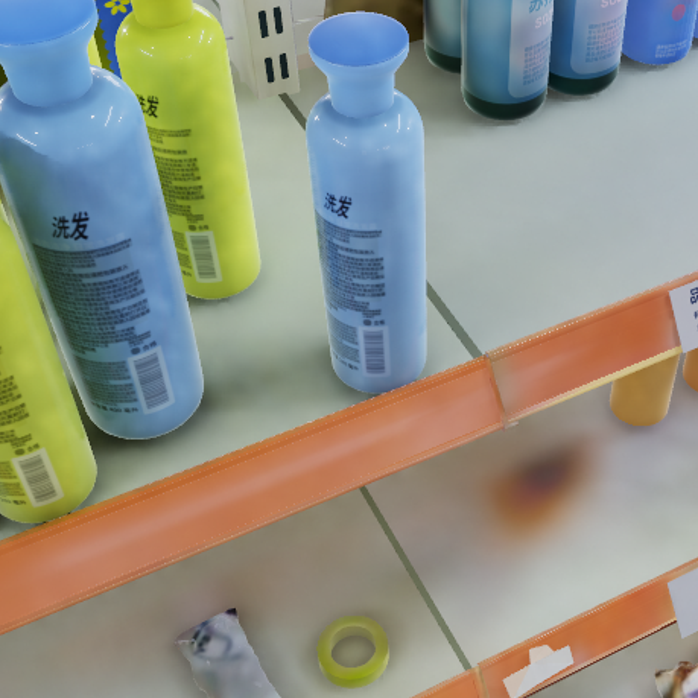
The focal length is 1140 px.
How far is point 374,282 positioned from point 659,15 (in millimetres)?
355

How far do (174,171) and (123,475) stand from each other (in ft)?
0.488

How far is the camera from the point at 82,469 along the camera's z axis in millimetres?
534

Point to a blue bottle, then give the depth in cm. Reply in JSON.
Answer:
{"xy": [78, 207], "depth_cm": 46.0}

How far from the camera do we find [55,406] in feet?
1.640

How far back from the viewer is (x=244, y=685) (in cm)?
81.6

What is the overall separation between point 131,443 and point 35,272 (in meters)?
0.109

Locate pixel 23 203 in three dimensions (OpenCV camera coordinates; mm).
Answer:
(-126, -57, 463)

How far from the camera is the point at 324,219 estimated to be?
507 millimetres

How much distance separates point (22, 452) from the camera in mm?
501

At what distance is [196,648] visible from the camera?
84.4 cm

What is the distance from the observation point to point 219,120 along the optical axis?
1.833 ft

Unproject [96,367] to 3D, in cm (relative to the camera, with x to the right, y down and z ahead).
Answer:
(-11.1, 0.8, 52.6)

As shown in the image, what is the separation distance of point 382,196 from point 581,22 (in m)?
0.298

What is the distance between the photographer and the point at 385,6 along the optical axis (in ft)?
2.576
